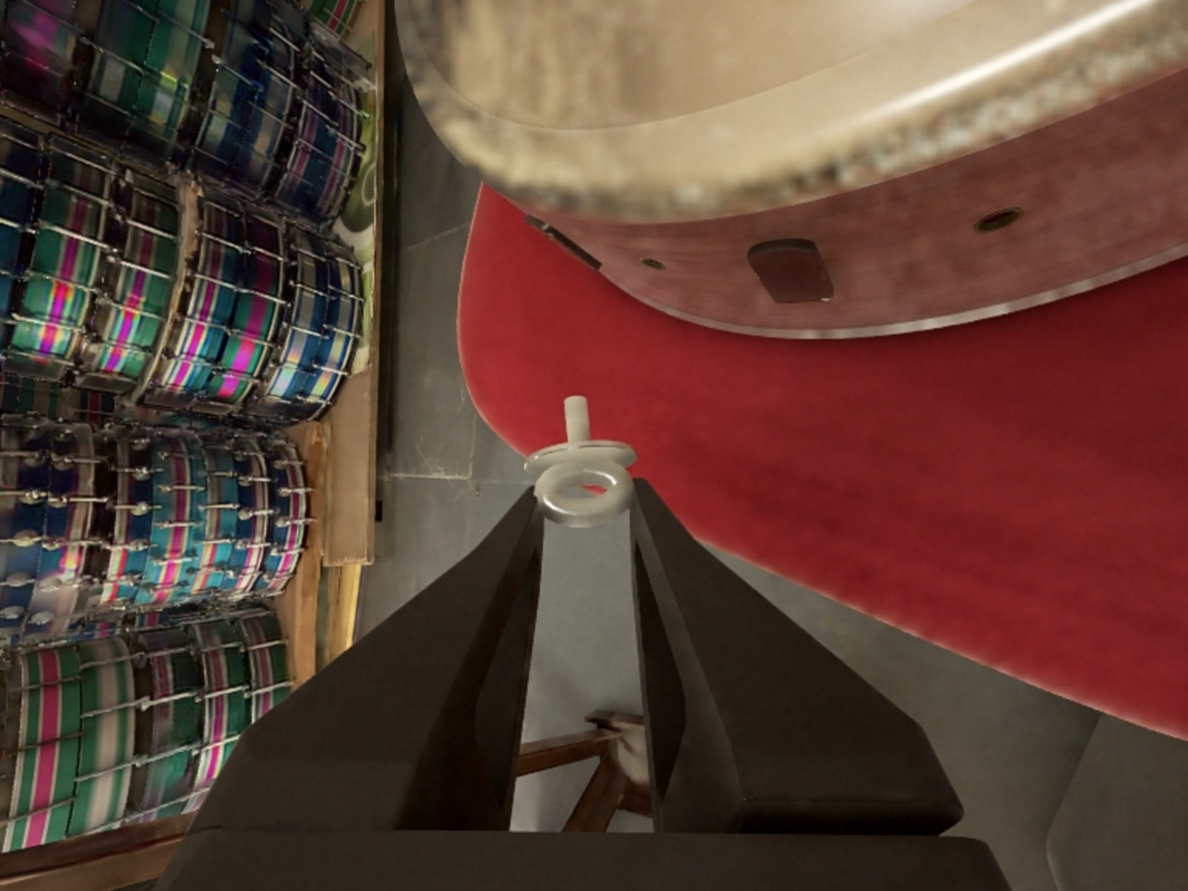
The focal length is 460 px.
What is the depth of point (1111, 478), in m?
0.123
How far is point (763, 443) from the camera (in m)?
0.178
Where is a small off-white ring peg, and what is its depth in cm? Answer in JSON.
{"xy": [579, 471], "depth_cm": 10.7}
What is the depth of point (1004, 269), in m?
0.115
